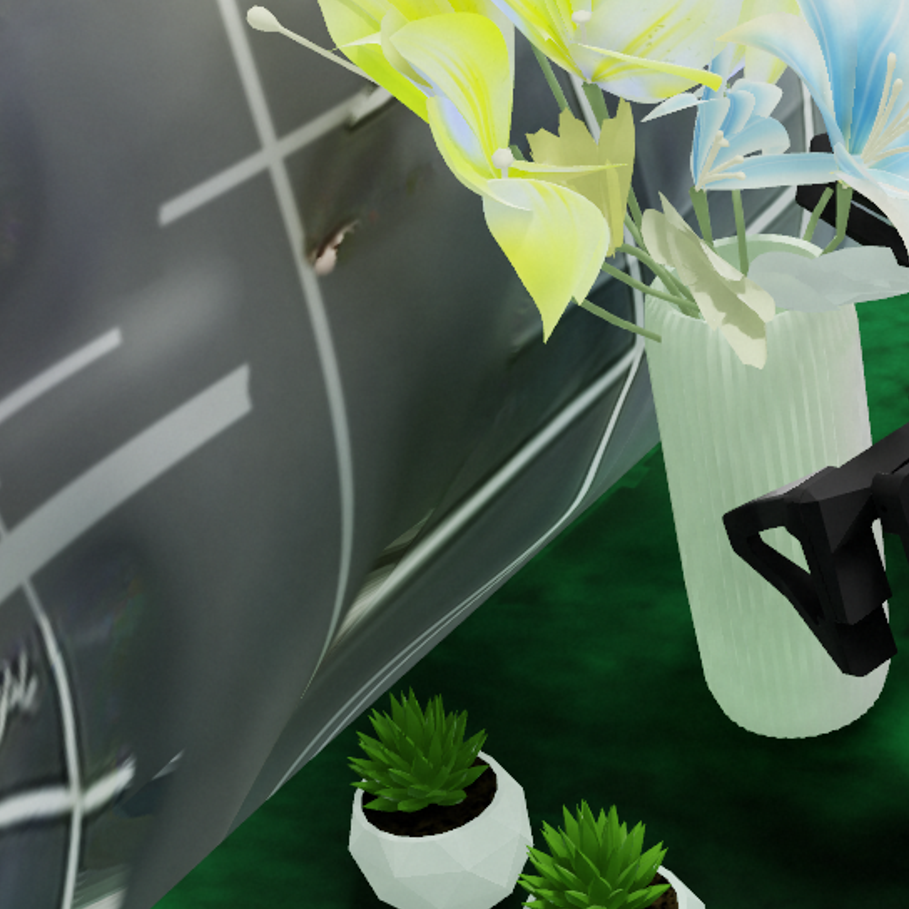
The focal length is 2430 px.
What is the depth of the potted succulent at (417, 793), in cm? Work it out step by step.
True size ≈ 8.1 cm
Endpoints: (367, 716), (492, 907)
Apparent size = √((492 − 367)² + (907 − 716)²) = 228 px
Distance from the camera = focal length × true size ÷ apparent size = 2430 × 8.1 ÷ 228 = 86.3 cm
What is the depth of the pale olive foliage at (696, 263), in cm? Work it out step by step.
True size ≈ 5.7 cm
Endpoints: (647, 209), (766, 340)
Apparent size = √((766 − 647)² + (340 − 209)²) = 177 px
Distance from the camera = focal length × true size ÷ apparent size = 2430 × 5.7 ÷ 177 = 78.3 cm
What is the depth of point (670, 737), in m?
0.918
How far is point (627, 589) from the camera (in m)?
1.004
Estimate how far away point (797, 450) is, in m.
0.829
